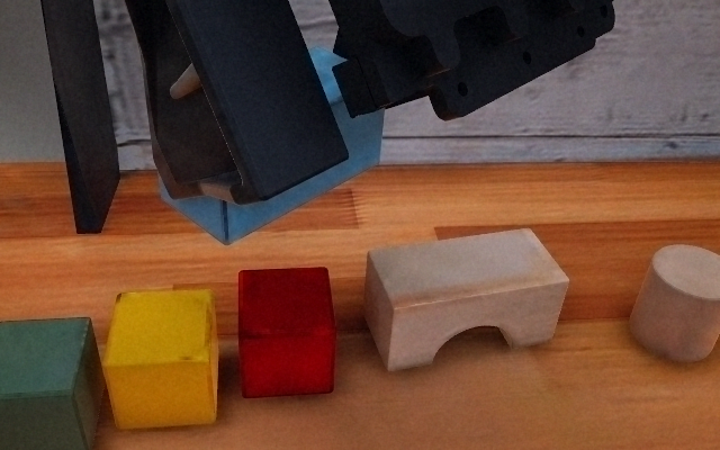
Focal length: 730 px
1. Does the cylinder located at (678,271) appear closer to the camera than the spot at (277,156) in this picture? (Y/N)
N
2. distance camera the red block located at (302,343)
Roughly 21.7 cm.
3. depth from camera for the yellow block located at (146,340)
Around 20.8 cm.
4. Can you tell how much farther the camera is from the spot at (632,197) than from the wooden arch block located at (513,294)?
Looks like 10.0 cm.
5. Camera-to-spot at (572,362) range?
25.0 cm or so.
6. Please compute the straight-line distance between the yellow block located at (146,340) and the spot at (628,219).
Approximately 21.4 cm.
7. Camera-to-spot at (569,299) range?
About 27.6 cm from the camera.
8. The spot at (684,272) — depth?
Approximately 24.5 cm.
